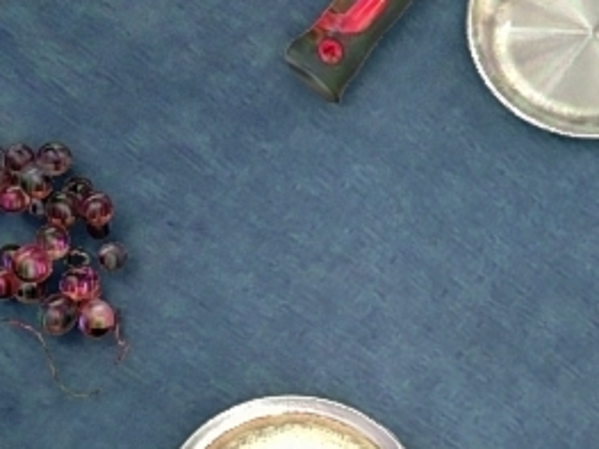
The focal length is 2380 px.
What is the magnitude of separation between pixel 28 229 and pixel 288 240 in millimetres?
140

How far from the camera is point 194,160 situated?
129.1 centimetres

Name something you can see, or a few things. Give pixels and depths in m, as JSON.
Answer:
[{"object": "metal bowl", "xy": [374, 441], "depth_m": 1.185}]

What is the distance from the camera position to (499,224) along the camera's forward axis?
1.262 m

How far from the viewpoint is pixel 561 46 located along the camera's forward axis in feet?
4.249

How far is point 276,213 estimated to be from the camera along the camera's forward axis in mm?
1276

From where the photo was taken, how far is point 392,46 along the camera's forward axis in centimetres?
130.5

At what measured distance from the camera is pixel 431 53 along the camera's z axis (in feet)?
4.270

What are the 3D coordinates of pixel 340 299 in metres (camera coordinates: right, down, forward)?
(0.022, 0.040, 1.255)

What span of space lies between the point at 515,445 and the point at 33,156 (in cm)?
29.7

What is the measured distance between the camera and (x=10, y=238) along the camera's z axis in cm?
128.5

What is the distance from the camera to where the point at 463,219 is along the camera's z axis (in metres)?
1.265

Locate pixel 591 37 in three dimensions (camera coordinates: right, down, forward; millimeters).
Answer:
(159, -102, 1296)

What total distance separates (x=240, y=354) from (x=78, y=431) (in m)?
0.093

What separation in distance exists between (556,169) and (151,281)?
224mm
